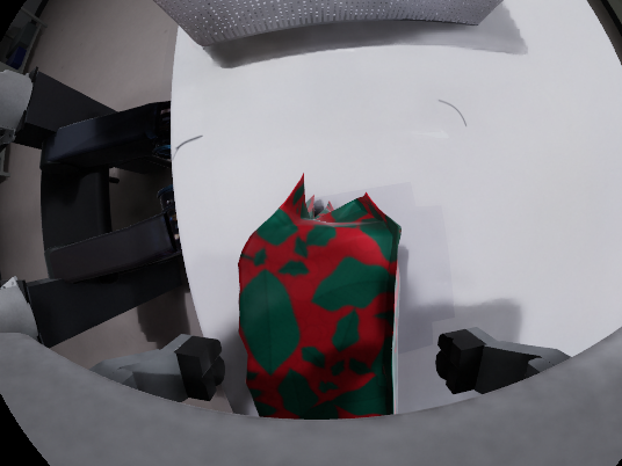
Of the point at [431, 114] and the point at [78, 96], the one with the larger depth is the point at [78, 96].
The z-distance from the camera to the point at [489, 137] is 18.6 cm.
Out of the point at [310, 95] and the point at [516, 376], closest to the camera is the point at [516, 376].
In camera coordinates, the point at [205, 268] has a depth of 20.7 cm.
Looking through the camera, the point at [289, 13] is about 16.7 cm away.
